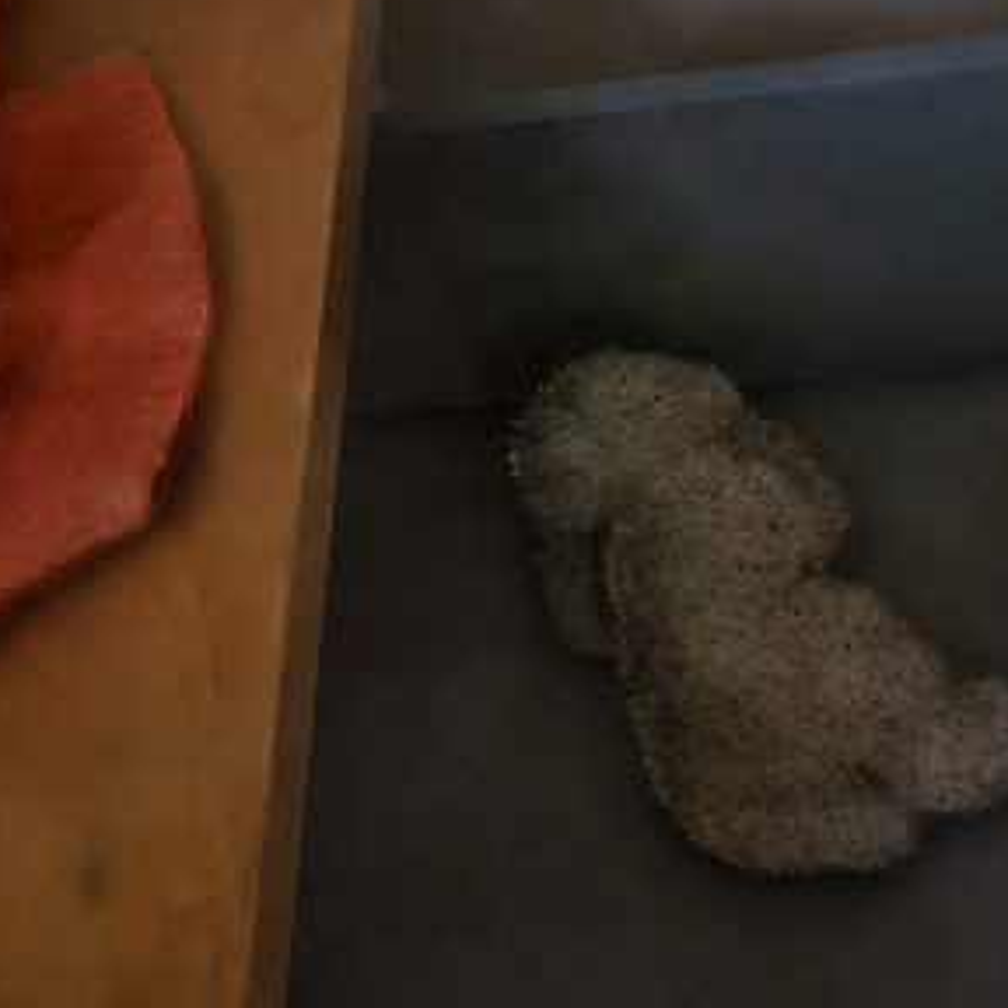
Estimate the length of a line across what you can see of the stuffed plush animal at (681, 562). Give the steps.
Actual size ≈ 18.4 cm
Edges: (533, 396), (927, 836)
Size in the image = √((927 − 533)² + (836 − 396)²) = 591 px
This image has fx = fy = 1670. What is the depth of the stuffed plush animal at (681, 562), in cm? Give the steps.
Distance = focal length × actual size / size in the image = 1670 × 18.4 / 591 = 52.0 cm
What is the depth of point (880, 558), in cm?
56.9
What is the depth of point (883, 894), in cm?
50.8
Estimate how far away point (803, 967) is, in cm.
50.2
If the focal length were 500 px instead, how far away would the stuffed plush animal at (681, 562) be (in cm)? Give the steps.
Distance = focal length × actual size / size in the image = 500 × 18.4 / 591 = 15.6 cm
